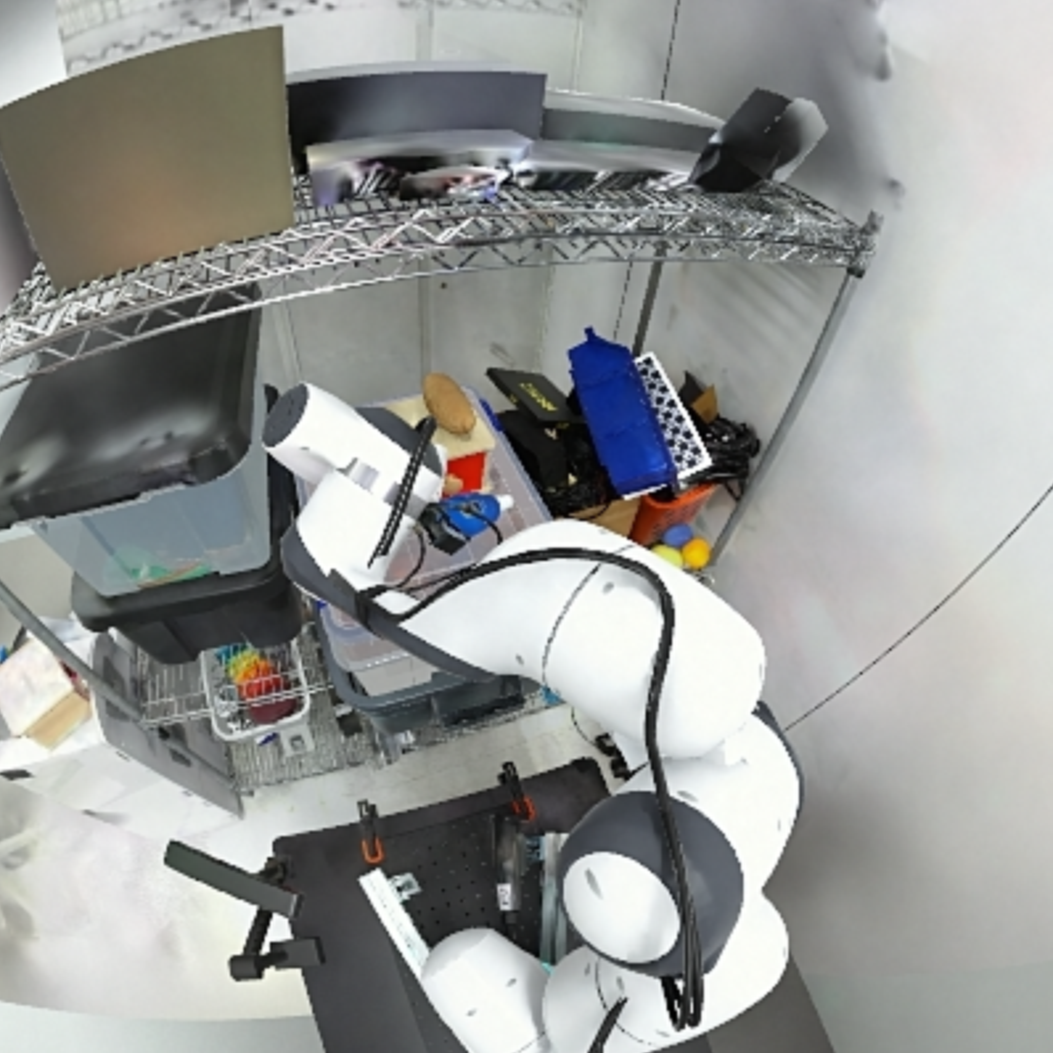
the flat black box at (535, 395) or the tan bin at (91, 207) nearer camera: The tan bin.
the clear bin at (107, 554) observed depth: 28 in.
the blue tray at (607, 414) distance from viewpoint: 42 in.
